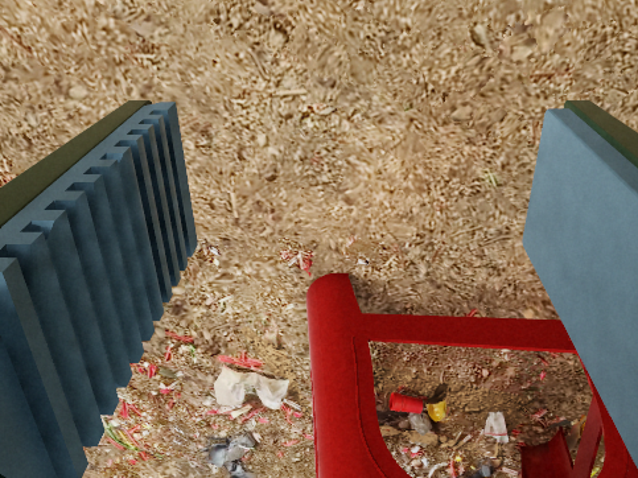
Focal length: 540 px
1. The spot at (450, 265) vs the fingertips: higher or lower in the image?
lower
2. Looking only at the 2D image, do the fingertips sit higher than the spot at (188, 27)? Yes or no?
no
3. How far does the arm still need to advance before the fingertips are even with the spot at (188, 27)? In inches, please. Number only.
12.9
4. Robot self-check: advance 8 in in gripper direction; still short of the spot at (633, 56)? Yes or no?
yes
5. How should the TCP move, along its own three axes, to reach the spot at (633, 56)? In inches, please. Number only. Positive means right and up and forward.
[7.8, -1.9, 12.9]
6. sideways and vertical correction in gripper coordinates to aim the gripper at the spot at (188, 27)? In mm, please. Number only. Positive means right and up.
[-120, -30]
